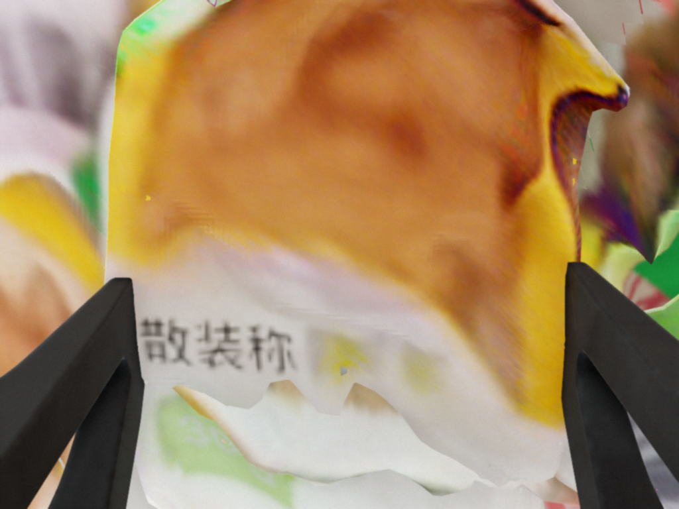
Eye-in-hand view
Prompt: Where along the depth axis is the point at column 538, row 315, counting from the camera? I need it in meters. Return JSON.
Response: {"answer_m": 0.128}

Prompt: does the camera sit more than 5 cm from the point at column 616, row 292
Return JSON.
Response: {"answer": true}

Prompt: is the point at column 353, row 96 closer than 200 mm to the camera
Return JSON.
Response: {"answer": true}

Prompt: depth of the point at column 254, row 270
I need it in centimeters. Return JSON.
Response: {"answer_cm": 12.7}

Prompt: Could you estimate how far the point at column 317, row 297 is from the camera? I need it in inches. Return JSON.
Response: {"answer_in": 5.0}

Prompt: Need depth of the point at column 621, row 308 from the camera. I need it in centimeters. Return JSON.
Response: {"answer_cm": 11.0}

